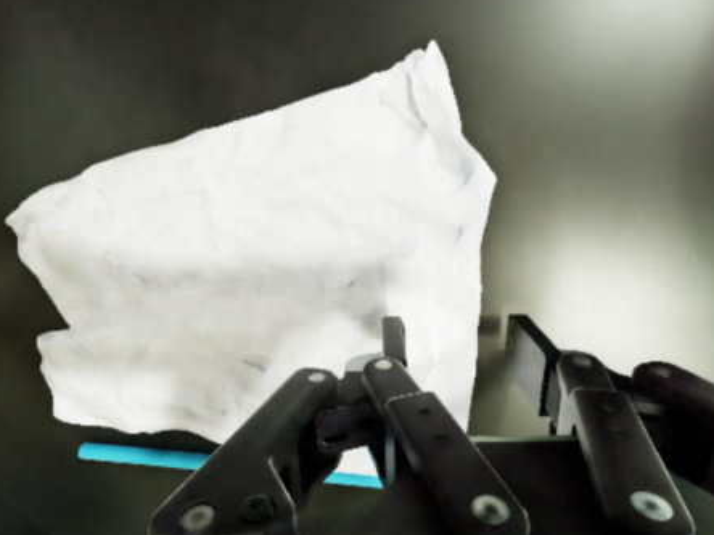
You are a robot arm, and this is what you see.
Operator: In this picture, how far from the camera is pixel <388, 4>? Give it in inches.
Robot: 6in
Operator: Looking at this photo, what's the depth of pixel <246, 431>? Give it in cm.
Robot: 9cm
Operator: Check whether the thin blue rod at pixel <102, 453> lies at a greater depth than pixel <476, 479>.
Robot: yes
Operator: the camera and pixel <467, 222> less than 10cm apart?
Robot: no
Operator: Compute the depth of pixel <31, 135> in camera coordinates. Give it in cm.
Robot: 18cm
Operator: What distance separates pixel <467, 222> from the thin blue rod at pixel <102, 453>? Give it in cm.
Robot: 20cm
